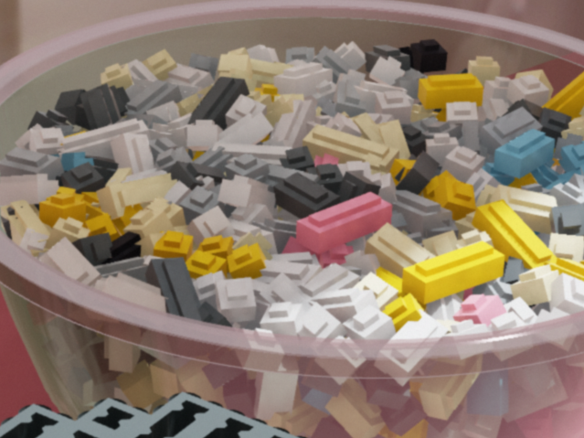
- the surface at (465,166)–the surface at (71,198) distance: 8.4 centimeters
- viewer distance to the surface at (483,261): 39.7 centimeters
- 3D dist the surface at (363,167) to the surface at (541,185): 3.7 centimeters
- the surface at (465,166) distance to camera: 43.9 centimeters
